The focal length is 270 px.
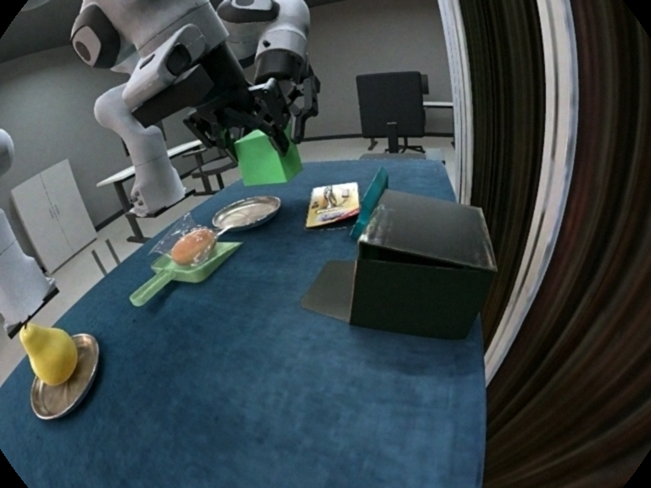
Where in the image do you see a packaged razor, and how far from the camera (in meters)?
(340,201), 0.473 meters

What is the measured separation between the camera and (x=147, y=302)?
305 millimetres

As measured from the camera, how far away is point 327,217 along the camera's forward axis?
422 millimetres

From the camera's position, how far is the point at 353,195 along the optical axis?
0.48 metres

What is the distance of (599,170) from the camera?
14.2cm

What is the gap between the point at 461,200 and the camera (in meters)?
0.71

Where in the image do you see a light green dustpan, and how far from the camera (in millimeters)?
[202, 273], 327 millimeters

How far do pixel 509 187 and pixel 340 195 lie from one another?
30.6 cm

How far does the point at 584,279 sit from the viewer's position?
0.18 meters

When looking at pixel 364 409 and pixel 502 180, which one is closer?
pixel 364 409

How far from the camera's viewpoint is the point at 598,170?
0.14m

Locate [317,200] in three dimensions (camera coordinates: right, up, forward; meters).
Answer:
(-0.015, 0.083, 0.497)

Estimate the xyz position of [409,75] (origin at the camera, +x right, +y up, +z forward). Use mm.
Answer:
(489, 975, 1269)

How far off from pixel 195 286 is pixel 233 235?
13.5 cm

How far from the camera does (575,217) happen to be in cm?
18.1

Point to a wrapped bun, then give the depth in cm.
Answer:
(187,239), 35.9 cm

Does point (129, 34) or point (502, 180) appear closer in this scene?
point (129, 34)

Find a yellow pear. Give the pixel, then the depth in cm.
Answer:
[62, 360], 17.1 cm

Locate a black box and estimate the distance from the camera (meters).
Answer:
(407, 235), 0.192 meters

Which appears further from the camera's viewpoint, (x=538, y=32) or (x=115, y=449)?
(x=538, y=32)

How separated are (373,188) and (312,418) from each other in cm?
31.5

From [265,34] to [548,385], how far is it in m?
0.68

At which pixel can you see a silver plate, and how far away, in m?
(243, 219), 0.488 m
